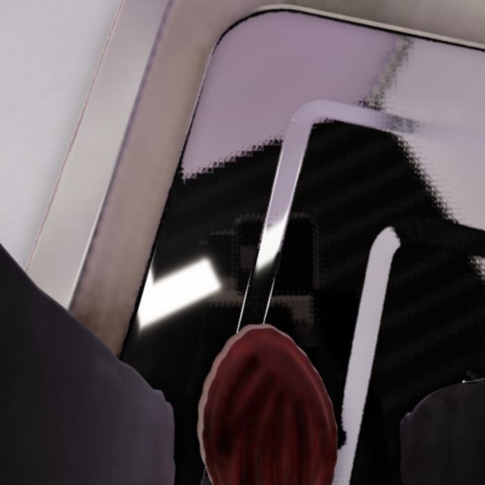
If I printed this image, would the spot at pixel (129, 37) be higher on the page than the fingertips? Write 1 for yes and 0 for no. 1
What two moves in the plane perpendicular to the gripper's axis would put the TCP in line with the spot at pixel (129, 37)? Left 3.0 cm, then up 5.7 cm
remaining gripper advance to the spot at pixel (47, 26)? ~6.0 cm
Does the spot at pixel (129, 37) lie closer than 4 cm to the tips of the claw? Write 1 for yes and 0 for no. 0
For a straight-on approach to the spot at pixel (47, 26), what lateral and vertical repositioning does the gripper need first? Left 5.2 cm, then up 6.2 cm
